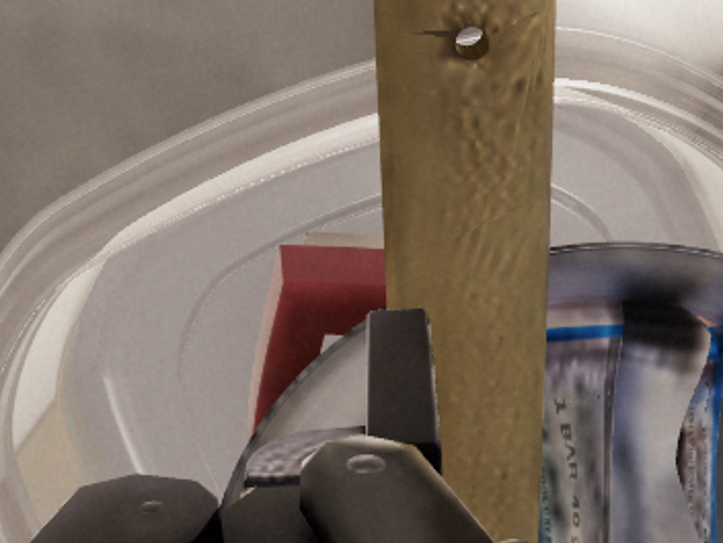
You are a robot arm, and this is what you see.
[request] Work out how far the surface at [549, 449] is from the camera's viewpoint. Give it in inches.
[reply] Estimated at 9.2 in.
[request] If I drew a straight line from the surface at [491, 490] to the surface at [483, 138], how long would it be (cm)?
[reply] They're about 5.7 cm apart.
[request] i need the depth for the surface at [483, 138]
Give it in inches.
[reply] It's roughly 7.7 in from the lens.
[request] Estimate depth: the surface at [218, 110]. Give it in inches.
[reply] Roughly 10.9 in from the viewpoint.
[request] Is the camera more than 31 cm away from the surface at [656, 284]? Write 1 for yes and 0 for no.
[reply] 0
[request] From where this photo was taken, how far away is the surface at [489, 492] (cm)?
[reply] I'd say 21.7 cm.
